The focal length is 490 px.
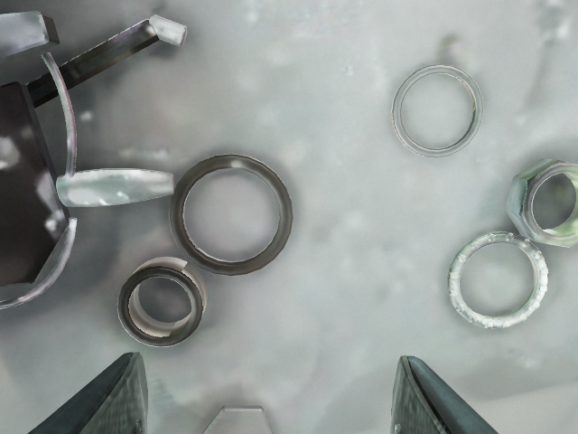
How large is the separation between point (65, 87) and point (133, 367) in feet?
0.349

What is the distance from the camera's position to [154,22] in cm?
16.3

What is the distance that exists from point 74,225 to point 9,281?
0.028 metres

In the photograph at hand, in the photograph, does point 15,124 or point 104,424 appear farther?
point 15,124

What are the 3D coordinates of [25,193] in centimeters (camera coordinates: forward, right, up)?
(15.8, -8.4, 0.8)

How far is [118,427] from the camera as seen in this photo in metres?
0.078

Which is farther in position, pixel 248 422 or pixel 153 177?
pixel 248 422

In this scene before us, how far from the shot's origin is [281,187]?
17.7 centimetres

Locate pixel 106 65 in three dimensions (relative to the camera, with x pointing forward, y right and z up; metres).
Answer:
(0.165, -0.061, 0.050)

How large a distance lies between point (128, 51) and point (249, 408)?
138 mm

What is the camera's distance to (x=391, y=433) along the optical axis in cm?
9.2

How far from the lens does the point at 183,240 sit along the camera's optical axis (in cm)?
17.9

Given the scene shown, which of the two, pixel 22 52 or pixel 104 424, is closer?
pixel 104 424

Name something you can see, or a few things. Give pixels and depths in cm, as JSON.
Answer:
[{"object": "thin ring", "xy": [425, 151], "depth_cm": 17.8}, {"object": "dark ring", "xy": [178, 199], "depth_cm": 17.6}, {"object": "hex nut", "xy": [523, 203], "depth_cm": 17.3}, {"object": "notched metal ring", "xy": [528, 249], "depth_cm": 18.5}, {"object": "short hollow cylinder", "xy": [168, 336], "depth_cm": 17.5}]

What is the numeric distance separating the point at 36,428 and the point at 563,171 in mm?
172

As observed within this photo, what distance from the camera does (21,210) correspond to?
0.522ft

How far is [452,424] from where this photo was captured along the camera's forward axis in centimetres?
7.1

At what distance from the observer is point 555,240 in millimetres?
175
